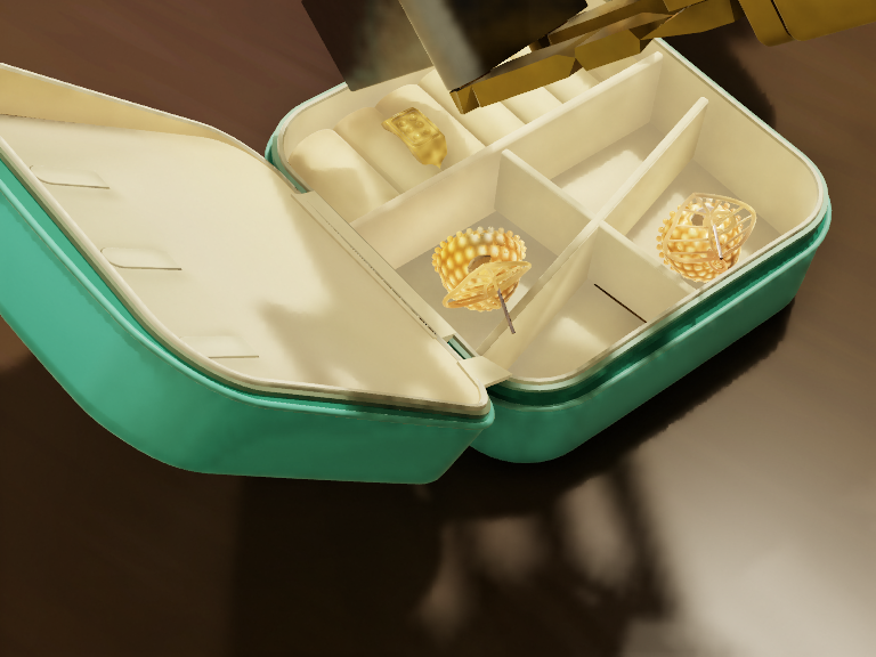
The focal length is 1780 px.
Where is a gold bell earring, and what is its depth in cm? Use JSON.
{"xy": [716, 230], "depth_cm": 37.1}
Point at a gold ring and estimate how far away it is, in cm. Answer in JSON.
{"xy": [432, 148], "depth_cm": 39.0}
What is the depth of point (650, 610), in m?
0.349
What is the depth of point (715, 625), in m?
0.348
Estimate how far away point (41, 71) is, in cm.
43.1
